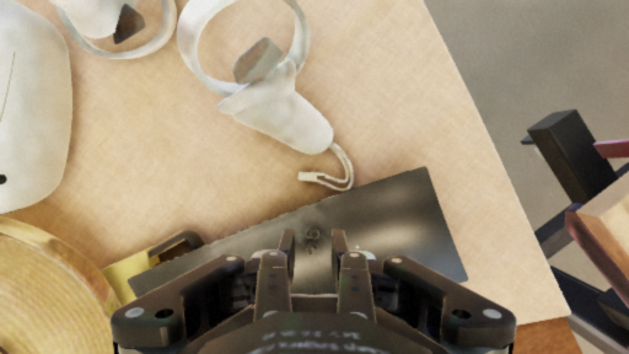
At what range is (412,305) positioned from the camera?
0.163m

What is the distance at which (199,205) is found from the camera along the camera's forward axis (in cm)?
33.2

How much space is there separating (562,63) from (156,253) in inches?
48.28

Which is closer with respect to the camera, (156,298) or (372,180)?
(156,298)

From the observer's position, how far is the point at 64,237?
0.335 meters

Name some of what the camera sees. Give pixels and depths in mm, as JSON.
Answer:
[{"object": "white vr controller", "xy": [273, 106], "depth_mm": 267}]

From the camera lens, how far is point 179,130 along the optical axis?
32.8 centimetres

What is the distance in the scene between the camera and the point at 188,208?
332 mm

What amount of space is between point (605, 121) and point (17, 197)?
1375 mm

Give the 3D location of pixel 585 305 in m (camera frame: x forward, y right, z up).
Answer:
(0.573, 0.429, -0.203)

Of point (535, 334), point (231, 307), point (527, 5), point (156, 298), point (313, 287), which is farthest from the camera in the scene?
point (527, 5)

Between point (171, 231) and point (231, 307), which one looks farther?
point (171, 231)

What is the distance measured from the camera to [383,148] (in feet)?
1.071

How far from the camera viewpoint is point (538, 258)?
1.091ft

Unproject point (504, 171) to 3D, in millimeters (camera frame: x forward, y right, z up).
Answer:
(328, 172, 5)

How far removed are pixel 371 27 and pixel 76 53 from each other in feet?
0.867

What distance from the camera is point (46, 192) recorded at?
11.77 inches

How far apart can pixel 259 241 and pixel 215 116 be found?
11.9 cm
